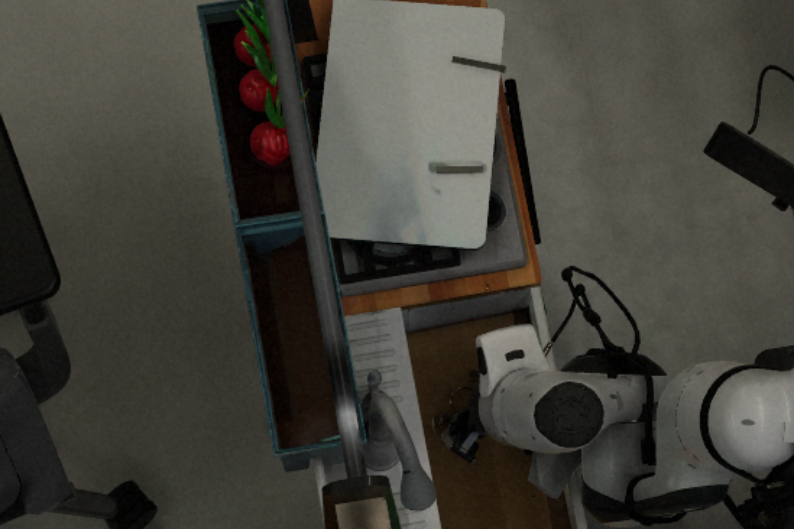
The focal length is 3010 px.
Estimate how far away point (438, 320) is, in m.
3.45
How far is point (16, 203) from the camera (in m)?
3.25
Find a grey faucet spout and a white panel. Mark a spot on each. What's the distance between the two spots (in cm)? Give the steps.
Grey faucet spout: at (381, 424), depth ≈ 320.1 cm
White panel: at (425, 171), depth ≈ 337.9 cm
Difference across the image ≈ 28.8 cm
Depth difference = 337.9 - 320.1 = 17.8 cm
Distance = sqrt(difference across the image^2 + depth difference^2) = sqrt(28.8^2 + 17.8^2) = 33.9 cm
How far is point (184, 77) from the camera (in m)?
4.08
